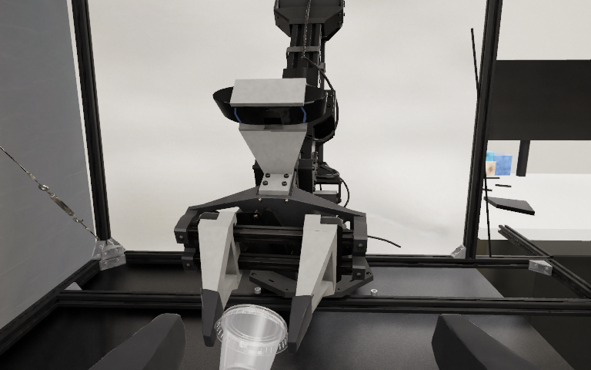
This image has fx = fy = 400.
**what depth is pixel x=515, y=235 at**
898 millimetres.

**is the flat black slab at x=502, y=202 closer than 800 millimetres to the camera
Write 1 for yes and 0 for no.**
0

**Of the two, pixel x=428, y=254 and pixel x=379, y=322, which one is farther back?**
Pixel x=428, y=254.

**I'm checking: pixel x=305, y=368 further than 950 millimetres from the camera? Write 1 for yes and 0 for no.**
0

**What's the camera's distance to pixel x=3, y=354?**
524 millimetres.

**Is it pixel x=308, y=355 or pixel x=222, y=99 that's closer to the camera?**
Pixel x=222, y=99.

**Now find how far pixel x=305, y=368 is from the flat black slab at x=502, y=202.**
930 millimetres.

